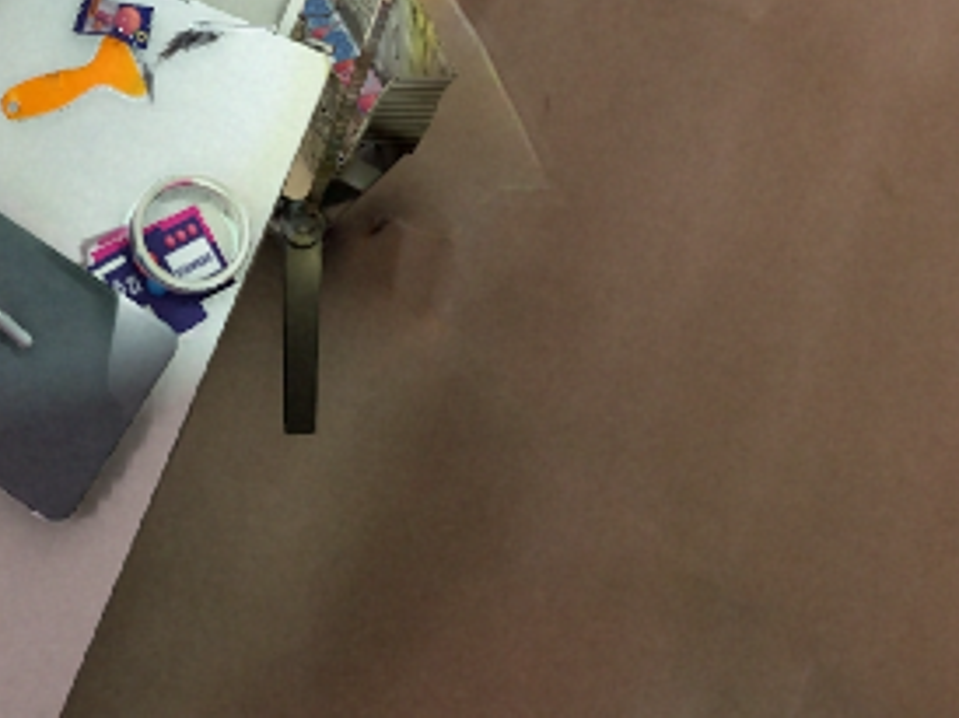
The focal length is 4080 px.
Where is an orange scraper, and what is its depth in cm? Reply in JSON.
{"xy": [57, 85], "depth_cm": 318.3}
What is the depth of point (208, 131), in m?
3.20
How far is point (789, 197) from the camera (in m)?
4.05
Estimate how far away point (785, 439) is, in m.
3.98
